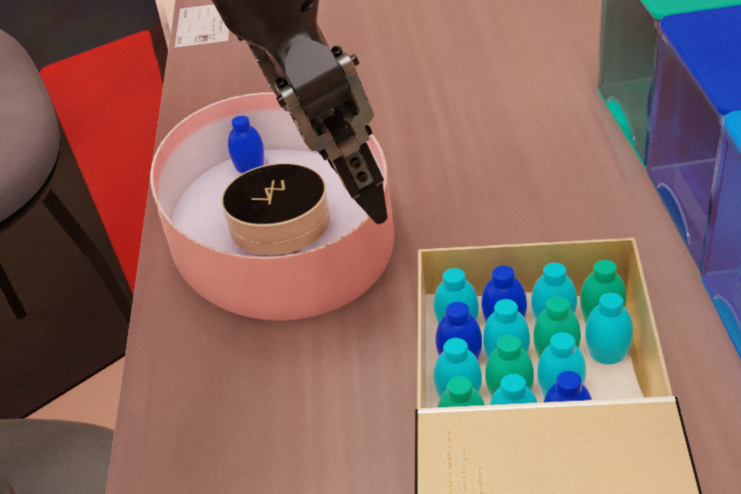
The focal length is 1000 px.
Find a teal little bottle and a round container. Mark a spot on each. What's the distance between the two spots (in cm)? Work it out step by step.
Teal little bottle: pixel (604, 341), depth ≈ 56.5 cm
Round container: pixel (252, 216), depth ≈ 68.3 cm
Gap across the image ≈ 23.2 cm
Depth gap = 68.3 - 56.5 = 11.8 cm
Distance = √(gap across the image² + depth gap²) = √(23.2² + 11.8²) = 26.0 cm
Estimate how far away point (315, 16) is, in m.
0.469
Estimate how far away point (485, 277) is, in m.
0.611
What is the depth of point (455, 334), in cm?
56.6
